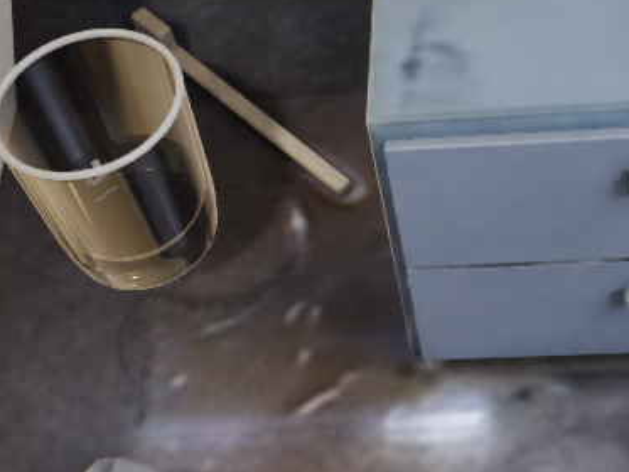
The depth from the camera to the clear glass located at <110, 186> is 0.47 metres.
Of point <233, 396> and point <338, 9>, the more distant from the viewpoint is point <338, 9>.
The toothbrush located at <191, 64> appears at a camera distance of 0.60 metres.
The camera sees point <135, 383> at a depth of 0.51 metres.
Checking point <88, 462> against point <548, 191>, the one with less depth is point <548, 191>.
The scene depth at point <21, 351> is 0.53 metres.
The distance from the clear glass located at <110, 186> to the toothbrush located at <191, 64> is 0.14 metres.
